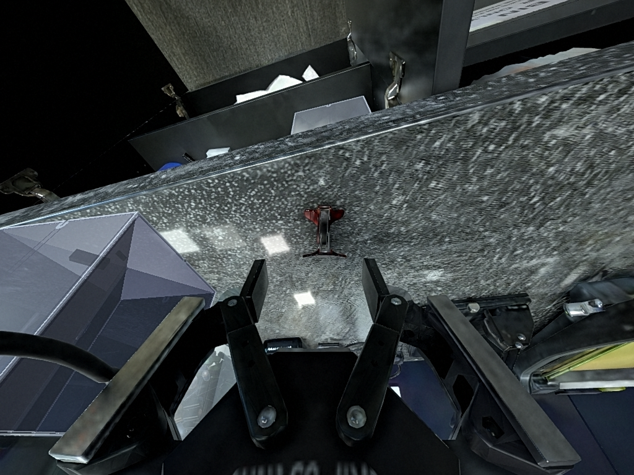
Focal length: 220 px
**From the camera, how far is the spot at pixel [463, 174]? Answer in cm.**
17.6 cm

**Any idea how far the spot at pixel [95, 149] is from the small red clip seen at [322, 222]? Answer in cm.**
55.7 cm

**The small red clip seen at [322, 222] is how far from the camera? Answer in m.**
0.206 m

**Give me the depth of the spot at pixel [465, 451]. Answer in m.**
0.068 m

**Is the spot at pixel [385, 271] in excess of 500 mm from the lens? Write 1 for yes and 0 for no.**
0

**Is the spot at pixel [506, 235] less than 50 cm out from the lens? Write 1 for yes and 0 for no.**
1

